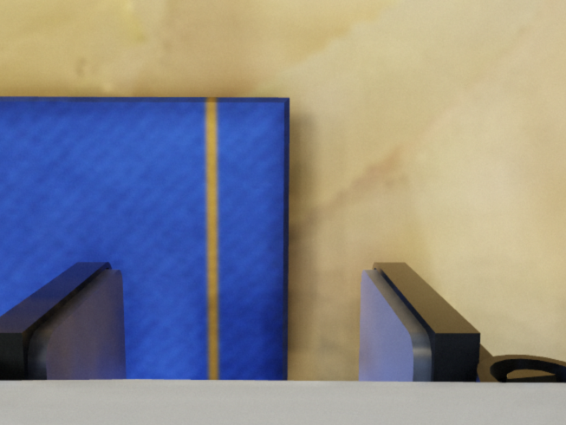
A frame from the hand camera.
Measured from the camera, is pixel (458, 386) farther than pixel (87, 182)?
[A] No
[B] Yes
Answer: [A]
how far is it pixel (458, 386) to pixel (74, 251)
[A] 4 in
[B] 3 in
[C] 7 in
Answer: [A]
Let me know the depth of pixel (74, 251).
[A] 7 in
[B] 5 in
Answer: [B]
Can you tell if pixel (251, 0) is more than 10 in away from the camera?
[A] No
[B] Yes
Answer: [A]
